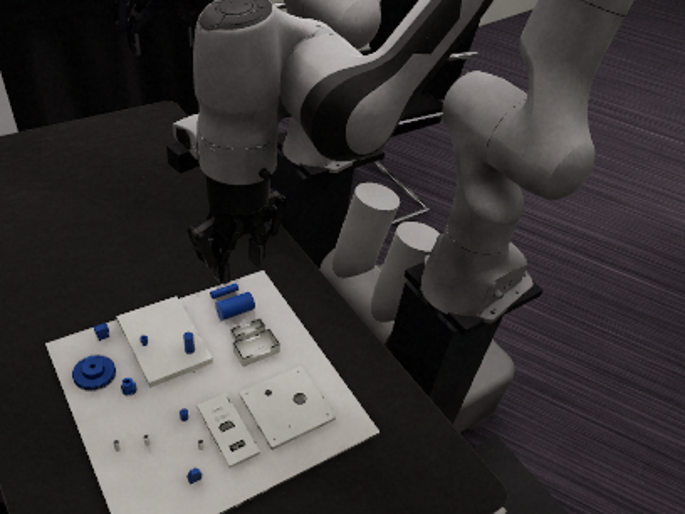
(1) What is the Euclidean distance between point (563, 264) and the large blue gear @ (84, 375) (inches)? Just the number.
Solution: 77.0
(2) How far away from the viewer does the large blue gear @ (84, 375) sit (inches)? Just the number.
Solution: 35.9
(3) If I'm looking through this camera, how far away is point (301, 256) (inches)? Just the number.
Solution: 46.8
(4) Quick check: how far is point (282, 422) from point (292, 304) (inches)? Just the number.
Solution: 9.9
